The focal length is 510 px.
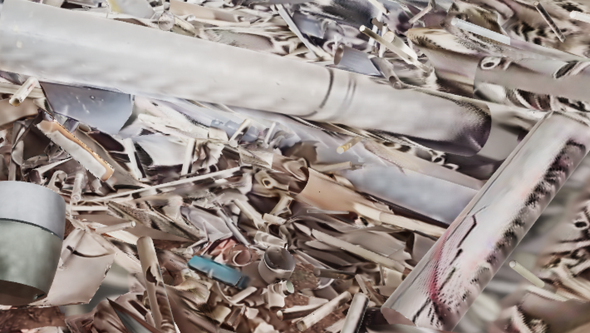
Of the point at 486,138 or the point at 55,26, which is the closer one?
the point at 55,26

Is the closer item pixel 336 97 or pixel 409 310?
pixel 409 310

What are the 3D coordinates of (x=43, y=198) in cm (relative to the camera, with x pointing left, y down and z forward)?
(25.5, 3.2, 51.1)

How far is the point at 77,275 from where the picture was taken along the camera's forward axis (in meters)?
1.08

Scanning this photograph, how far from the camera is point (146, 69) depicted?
4.104 ft

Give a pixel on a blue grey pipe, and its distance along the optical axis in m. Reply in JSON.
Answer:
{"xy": [409, 182], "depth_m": 1.539}

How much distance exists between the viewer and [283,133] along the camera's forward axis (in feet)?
5.18

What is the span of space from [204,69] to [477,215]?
0.76 metres

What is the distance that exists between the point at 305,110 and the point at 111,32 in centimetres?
53.0

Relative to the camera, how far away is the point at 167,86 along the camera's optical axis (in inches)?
50.55

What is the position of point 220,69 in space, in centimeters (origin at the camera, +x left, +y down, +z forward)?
(19.0, -24.8, 130.1)

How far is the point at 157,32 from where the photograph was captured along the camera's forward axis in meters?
1.29

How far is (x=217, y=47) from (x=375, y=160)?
58.9 centimetres

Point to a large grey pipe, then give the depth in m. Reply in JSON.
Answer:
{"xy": [174, 69], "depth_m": 1.268}

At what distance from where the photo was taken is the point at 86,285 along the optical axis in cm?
106.7

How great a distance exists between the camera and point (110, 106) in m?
1.31

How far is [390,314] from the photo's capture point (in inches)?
48.79

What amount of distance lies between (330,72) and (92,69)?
0.62 metres

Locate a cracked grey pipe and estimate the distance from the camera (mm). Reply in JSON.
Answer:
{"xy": [449, 280], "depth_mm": 1157}

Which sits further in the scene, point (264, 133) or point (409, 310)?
point (264, 133)
